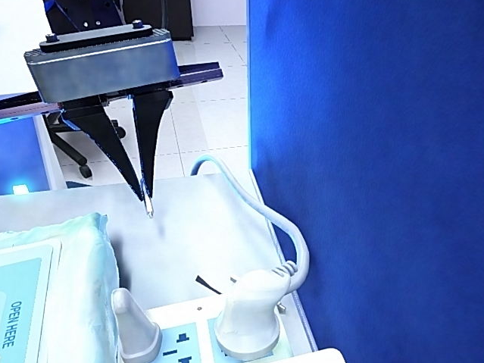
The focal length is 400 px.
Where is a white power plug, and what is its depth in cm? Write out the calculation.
Location: (253, 316)
Edges: (239, 359), (263, 269)
Apparent size = sqrt((263 - 239)^2 + (359 - 269)^2) = 93 px
Actual size: about 5.1 cm
Distance = focal length * actual size / apparent size = 400 * 5.1 / 93 = 21.9 cm
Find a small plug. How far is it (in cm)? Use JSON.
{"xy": [141, 345], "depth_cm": 21.3}
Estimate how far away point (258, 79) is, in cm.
33.7
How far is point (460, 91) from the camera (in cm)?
10.1
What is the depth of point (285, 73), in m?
0.255
